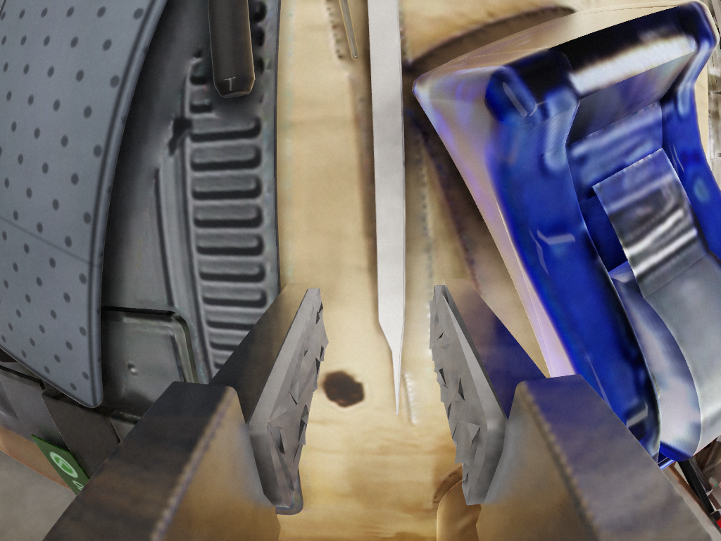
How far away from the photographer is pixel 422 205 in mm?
78

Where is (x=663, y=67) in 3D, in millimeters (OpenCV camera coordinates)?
(42, -28, 32)

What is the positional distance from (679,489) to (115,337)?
0.314 metres

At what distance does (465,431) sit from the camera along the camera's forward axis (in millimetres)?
40

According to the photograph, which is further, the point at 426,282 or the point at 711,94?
the point at 711,94

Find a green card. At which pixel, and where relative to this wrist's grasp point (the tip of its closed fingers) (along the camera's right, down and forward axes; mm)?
(70, 467), offset (-136, 80, 39)

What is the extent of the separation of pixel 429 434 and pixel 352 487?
3.6 centimetres

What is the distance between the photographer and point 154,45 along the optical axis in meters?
0.063

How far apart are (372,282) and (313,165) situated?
3.0 cm

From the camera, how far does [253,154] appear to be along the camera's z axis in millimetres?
72

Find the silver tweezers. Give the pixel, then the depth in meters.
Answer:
(379, 20), 0.061 meters

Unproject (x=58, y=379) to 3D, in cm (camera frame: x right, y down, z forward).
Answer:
(-9.6, 3.4, 8.3)

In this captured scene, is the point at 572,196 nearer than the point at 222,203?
Yes

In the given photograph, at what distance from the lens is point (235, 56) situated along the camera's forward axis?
58 mm

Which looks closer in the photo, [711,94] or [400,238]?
[400,238]

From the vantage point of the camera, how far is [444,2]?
0.062m

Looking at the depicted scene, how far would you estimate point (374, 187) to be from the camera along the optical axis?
0.253 ft

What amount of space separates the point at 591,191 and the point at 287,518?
0.148 meters

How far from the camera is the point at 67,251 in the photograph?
70mm
